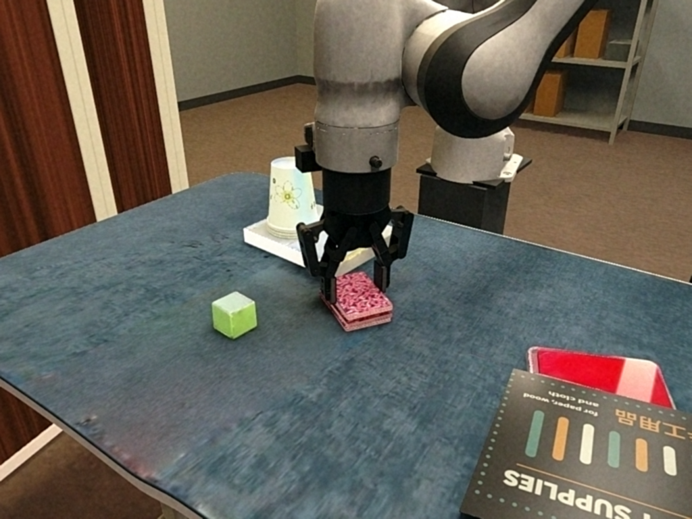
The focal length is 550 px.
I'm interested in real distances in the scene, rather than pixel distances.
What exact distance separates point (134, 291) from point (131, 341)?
112 millimetres

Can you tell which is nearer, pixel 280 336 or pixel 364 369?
pixel 364 369

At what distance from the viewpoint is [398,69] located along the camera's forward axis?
531 millimetres

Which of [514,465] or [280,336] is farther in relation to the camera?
[280,336]

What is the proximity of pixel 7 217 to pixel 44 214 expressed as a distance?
0.294ft

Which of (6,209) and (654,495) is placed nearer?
(654,495)

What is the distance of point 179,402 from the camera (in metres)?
0.536

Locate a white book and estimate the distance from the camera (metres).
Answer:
[276,246], 0.796 metres

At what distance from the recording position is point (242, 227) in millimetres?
891

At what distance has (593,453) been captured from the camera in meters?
0.441

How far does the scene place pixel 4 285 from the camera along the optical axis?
0.729 m

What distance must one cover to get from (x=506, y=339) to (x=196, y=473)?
0.358 metres

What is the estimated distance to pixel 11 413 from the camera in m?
1.302

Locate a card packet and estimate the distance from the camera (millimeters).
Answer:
[355, 300], 657 millimeters

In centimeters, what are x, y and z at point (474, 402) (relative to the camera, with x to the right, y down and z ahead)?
(12.4, 13.8, 53.7)

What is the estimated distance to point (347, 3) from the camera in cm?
48.9

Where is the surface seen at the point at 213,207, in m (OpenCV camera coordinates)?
(-0.231, -0.091, 0.965)

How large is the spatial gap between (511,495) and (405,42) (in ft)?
1.330

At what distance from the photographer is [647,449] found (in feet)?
1.458
